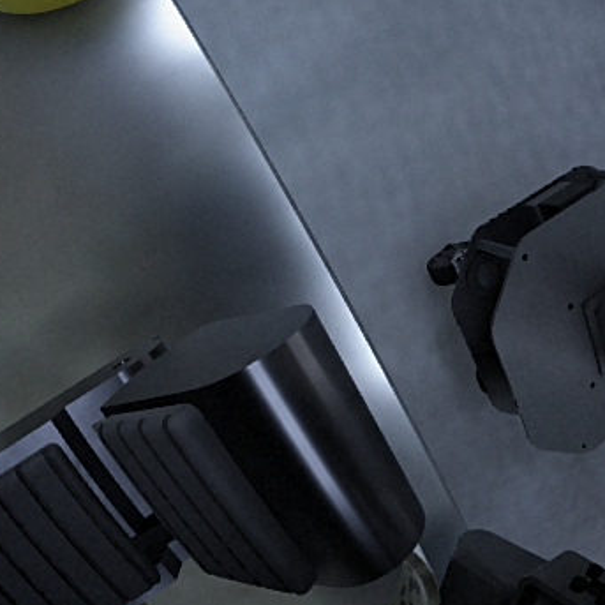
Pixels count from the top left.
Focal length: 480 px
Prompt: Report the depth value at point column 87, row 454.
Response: 1.9 in, roughly.

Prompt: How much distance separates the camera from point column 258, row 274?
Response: 7.0 in, roughly.

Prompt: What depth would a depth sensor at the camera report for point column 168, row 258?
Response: About 6.8 in.

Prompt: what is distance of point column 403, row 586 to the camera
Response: The depth is 4.8 in.

